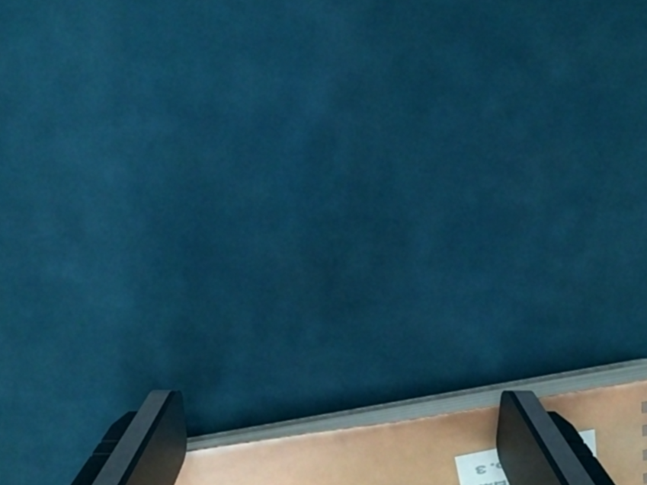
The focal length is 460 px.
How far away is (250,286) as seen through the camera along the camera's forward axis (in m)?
0.13

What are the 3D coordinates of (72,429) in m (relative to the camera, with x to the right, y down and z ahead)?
(-0.076, 0.057, 0.145)

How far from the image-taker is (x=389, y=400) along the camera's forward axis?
0.14 meters

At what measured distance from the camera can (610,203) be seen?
0.12 metres

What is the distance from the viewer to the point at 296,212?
0.396 feet

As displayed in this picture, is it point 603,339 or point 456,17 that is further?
point 603,339

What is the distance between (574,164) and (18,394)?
0.554 ft

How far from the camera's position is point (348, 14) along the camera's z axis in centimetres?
10.5

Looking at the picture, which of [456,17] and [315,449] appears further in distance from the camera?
[315,449]

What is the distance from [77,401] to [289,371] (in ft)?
0.21

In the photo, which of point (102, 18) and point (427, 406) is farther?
point (427, 406)

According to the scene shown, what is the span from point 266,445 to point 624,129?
125mm

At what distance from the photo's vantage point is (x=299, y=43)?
108 mm

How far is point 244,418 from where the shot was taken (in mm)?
142

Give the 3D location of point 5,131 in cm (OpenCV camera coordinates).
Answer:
(-7.9, -2.8, 11.7)

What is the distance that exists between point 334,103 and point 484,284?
0.06 meters

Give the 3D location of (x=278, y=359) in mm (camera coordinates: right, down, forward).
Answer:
(-13, 34, 135)

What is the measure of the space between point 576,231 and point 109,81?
12.3 centimetres

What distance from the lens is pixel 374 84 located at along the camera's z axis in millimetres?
110

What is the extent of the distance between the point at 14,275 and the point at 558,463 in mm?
142

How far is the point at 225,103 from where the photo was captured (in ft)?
0.37
